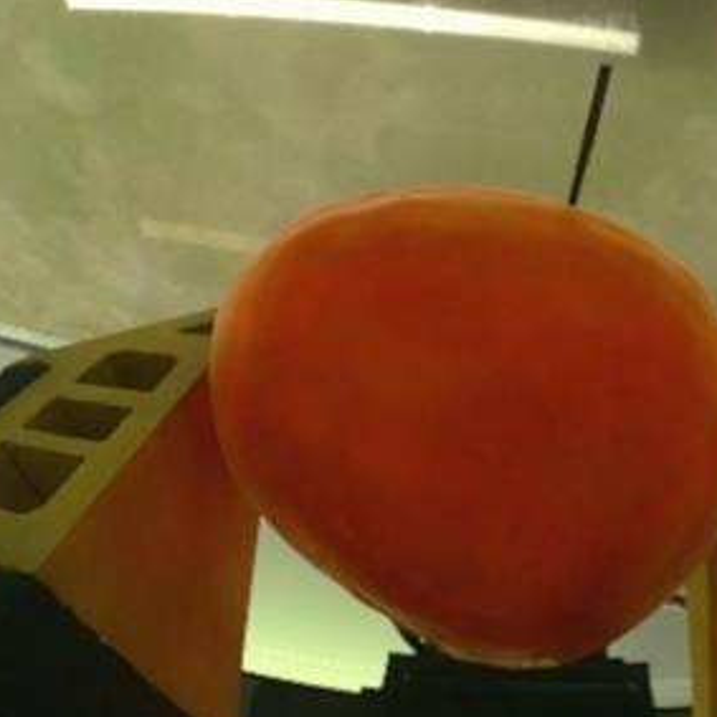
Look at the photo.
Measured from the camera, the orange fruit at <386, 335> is 5.2 centimetres away.
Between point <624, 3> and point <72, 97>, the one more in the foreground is point <624, 3>.
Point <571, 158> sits 14.6 centimetres from the camera.
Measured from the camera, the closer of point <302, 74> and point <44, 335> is point <302, 74>.
